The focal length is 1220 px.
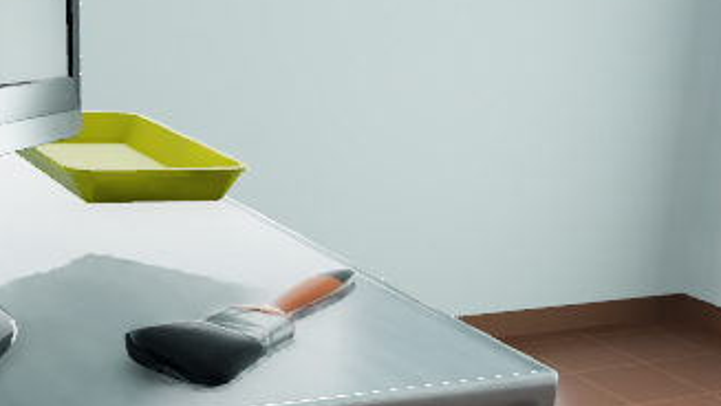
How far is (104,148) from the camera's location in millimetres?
1038

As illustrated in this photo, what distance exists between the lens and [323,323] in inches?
24.58

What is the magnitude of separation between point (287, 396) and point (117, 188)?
0.36 m

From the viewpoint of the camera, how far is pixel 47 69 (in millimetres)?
673

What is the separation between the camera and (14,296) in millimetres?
624

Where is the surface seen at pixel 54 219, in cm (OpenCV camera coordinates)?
(-19.2, 1.1, 79.2)

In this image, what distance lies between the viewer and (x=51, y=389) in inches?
19.90

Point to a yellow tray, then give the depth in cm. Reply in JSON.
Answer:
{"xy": [109, 144], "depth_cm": 105.9}

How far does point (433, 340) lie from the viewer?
0.61m

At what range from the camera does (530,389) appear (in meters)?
0.56

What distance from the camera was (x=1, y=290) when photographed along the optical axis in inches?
24.94

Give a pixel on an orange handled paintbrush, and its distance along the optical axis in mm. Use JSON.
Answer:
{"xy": [228, 332], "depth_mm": 565}

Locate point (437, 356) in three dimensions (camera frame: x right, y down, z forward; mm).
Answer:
(37, 74, 587)
